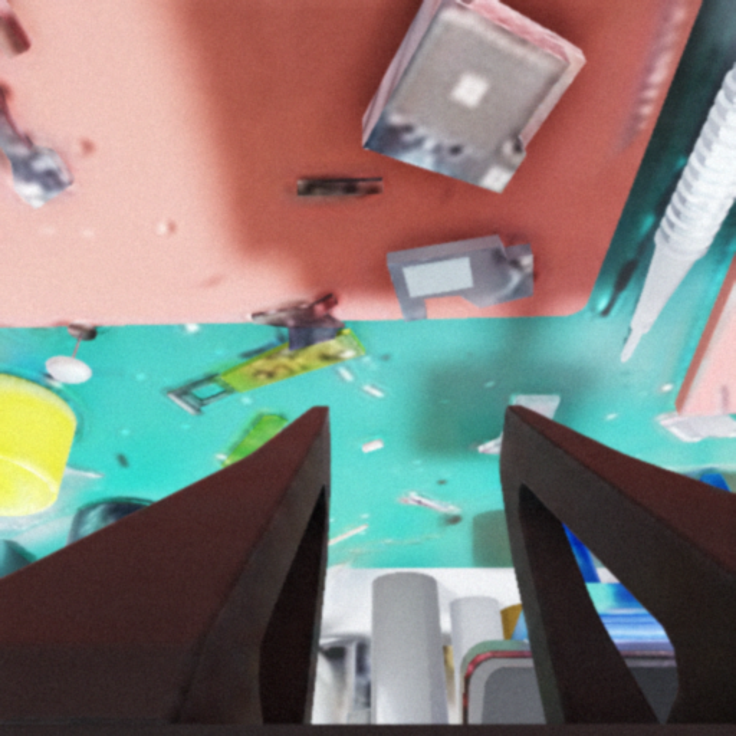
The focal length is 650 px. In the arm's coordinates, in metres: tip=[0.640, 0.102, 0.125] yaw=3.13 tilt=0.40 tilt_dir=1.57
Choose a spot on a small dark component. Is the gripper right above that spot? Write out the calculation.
Small dark component: pixel (312, 314)
Where the gripper would land: (406, 276)
Offset right in the picture: about -0.022 m
Offset up in the picture: about -0.015 m
Picture right, in the arm's axes = (cos(yaw), sin(yaw)) = (cos(3.13), sin(3.13)) = (-1.000, 0.012)
Picture up, in the arm's axes = (-sin(yaw), cos(yaw)) = (-0.012, -1.000)
Move = offset right * picture right + offset up * picture up = -0.022 * (-1.000, 0.012) + (-0.015) * (-0.012, -1.000) = (0.022, 0.015) m
New position = tip + move = (0.640, 0.102) + (0.022, 0.015) = (0.662, 0.117) m
Distance to move = sqrt(0.022^2 + 0.015^2) = 0.027 m
Lined up (within 0.02 m)? 0.027 >= 0.02, so no
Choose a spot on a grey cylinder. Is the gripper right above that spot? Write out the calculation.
Grey cylinder: pixel (414, 664)
Where the gripper would land: (406, 276)
Offset right in the picture: about 0.011 m
Offset up in the picture: about -0.198 m
Picture right, in the arm's axes = (cos(yaw), sin(yaw)) = (cos(3.13), sin(3.13)) = (-1.000, 0.012)
Picture up, in the arm's axes = (-sin(yaw), cos(yaw)) = (-0.012, -1.000)
Move = offset right * picture right + offset up * picture up = 0.011 * (-1.000, 0.012) + (-0.198) * (-0.012, -1.000) = (-0.009, 0.198) m
New position = tip + move = (0.640, 0.102) + (-0.009, 0.198) = (0.631, 0.300) m
Distance to move = sqrt((-0.009)^2 + 0.198^2) = 0.198 m
Lined up (within 0.02 m)? 0.198 >= 0.02, so no
